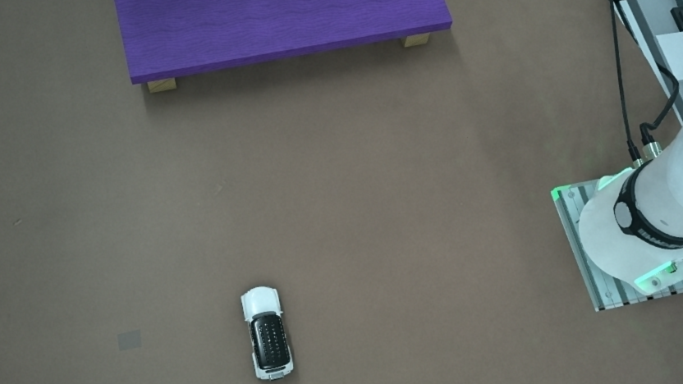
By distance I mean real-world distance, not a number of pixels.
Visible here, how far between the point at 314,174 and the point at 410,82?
229 mm

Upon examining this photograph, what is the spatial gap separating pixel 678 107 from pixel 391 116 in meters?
0.946

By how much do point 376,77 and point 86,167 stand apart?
0.463m

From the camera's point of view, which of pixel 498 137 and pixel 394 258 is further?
pixel 498 137

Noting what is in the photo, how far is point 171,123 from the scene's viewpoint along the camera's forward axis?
106.2 centimetres

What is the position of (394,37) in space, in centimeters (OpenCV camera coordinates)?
(8.2, -23.9, 108.6)

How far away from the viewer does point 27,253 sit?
96.3 cm

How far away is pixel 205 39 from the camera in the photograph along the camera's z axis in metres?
1.031

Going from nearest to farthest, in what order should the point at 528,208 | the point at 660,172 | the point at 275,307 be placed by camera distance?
the point at 660,172 < the point at 275,307 < the point at 528,208

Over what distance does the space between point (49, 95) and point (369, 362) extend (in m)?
0.615

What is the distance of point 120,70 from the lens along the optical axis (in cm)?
108.9

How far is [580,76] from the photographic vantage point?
1.173m

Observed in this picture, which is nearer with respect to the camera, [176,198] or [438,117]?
[176,198]

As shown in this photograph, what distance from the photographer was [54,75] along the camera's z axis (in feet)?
3.526

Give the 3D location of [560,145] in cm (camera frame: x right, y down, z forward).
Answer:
(35.0, -7.4, 111.5)

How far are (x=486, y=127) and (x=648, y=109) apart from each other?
0.936 ft

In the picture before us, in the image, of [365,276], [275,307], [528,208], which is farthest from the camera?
[528,208]

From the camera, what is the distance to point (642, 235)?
90.5cm

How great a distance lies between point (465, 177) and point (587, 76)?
29.8cm

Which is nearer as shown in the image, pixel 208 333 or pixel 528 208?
pixel 208 333

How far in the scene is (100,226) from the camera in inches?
38.88

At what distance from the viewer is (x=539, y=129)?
1.124 m

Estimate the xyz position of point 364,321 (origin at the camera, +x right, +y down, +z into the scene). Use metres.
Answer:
(0.031, 0.179, 0.971)
